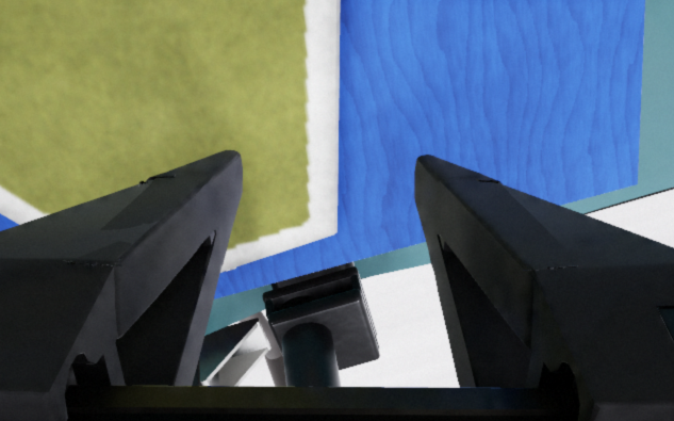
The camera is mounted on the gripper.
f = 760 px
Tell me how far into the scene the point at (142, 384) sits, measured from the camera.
13 centimeters
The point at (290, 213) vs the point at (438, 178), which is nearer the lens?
the point at (438, 178)
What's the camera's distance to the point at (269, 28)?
17 centimeters
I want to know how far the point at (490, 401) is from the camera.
9 centimeters
